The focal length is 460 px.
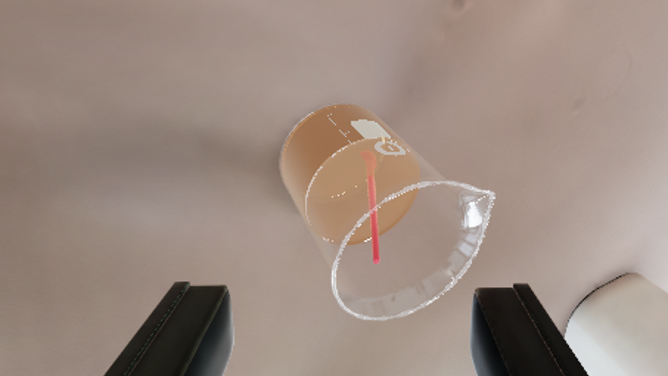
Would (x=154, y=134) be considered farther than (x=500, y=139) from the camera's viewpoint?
No

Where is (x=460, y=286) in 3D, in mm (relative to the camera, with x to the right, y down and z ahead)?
(115, 88, 410)

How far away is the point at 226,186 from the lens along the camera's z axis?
266mm

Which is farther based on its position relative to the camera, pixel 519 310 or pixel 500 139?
pixel 500 139

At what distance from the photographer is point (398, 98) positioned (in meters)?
0.28

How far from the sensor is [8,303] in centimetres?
25.6

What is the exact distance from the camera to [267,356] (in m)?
0.36

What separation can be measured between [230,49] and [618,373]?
0.50 meters

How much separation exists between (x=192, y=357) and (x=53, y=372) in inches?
9.53

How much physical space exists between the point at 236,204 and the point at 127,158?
6.4 centimetres

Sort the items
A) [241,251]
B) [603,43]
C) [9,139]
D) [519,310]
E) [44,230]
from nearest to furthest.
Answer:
[519,310] → [9,139] → [44,230] → [241,251] → [603,43]

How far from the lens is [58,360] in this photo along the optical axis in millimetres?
288

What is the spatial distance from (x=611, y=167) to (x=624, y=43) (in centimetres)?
12.5

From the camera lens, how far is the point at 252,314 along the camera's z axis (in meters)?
0.33

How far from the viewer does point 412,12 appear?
24.8 centimetres

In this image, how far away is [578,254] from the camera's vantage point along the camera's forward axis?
0.46 metres

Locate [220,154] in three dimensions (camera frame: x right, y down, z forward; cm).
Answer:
(-6.0, -1.9, 25.3)

